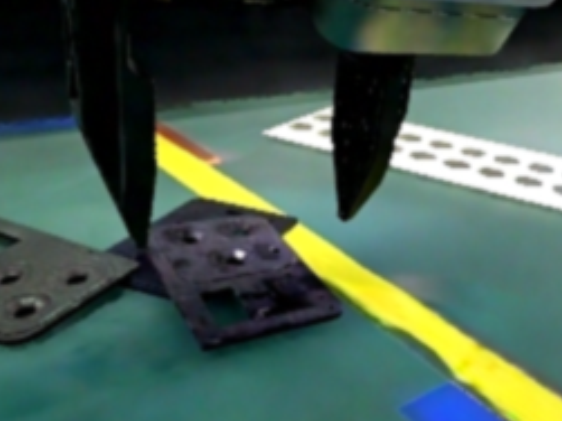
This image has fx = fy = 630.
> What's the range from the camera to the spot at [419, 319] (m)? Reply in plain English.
Around 0.208 meters.
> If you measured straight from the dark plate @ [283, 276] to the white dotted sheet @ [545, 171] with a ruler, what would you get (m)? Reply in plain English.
approx 0.188 meters
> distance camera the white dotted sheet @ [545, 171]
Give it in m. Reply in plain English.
Close to 0.335 meters.
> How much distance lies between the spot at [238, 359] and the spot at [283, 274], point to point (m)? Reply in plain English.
The distance is about 0.044 meters.
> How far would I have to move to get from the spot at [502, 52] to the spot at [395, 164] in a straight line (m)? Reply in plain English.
It's about 0.416 meters.
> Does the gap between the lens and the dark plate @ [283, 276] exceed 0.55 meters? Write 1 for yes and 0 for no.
0
